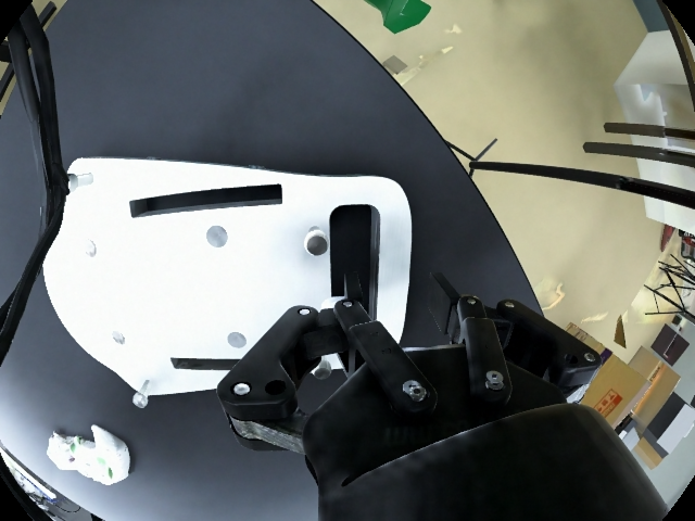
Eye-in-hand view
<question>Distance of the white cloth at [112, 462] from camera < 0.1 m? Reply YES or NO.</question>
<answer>NO</answer>
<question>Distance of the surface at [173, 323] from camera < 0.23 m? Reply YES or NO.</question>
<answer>YES</answer>
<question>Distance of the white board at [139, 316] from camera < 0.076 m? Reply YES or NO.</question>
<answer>NO</answer>
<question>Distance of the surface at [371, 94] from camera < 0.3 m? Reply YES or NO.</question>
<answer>YES</answer>
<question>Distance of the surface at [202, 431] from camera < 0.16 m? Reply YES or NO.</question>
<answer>NO</answer>
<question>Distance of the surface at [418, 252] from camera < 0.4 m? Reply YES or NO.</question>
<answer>YES</answer>
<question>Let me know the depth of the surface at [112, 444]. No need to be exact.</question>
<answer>~0.21 m</answer>
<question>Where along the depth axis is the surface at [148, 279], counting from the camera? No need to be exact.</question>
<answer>~0.15 m</answer>
